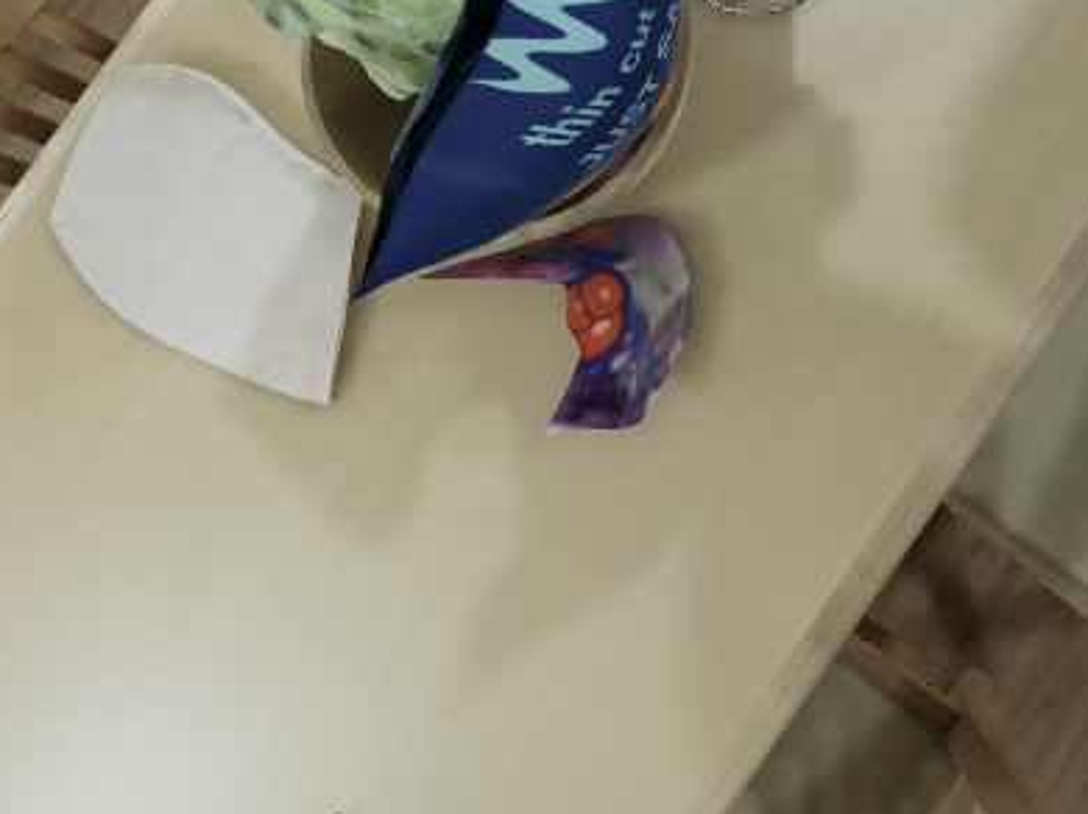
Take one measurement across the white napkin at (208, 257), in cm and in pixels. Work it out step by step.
Real size ≈ 19.3 cm
Edges: (170, 345), (268, 125)
Size in pixels = √((268 − 170)² + (345 − 125)²) = 241 px
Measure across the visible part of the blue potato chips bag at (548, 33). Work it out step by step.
Real size ≈ 12.6 cm
Edges: (460, 11), (674, 66)
Size in pixels = √((674 − 460)² + (66 − 11)²) = 221 px
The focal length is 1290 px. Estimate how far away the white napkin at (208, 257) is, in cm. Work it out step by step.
Depth = focal length × real size ÷ size in pixels = 1290 × 19.3 ÷ 241 = 103.3 cm
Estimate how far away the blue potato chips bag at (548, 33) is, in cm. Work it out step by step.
Depth = focal length × real size ÷ size in pixels = 1290 × 12.6 ÷ 221 = 73.5 cm
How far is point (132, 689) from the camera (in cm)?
99.2
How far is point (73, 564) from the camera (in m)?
1.01
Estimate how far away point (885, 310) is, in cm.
94.9
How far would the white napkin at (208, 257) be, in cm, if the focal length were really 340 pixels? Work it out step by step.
Depth = focal length × real size ÷ size in pixels = 340 × 19.3 ÷ 241 = 27.2 cm
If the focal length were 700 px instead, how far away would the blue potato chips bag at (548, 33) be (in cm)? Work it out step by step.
Depth = focal length × real size ÷ size in pixels = 700 × 12.6 ÷ 221 = 39.9 cm
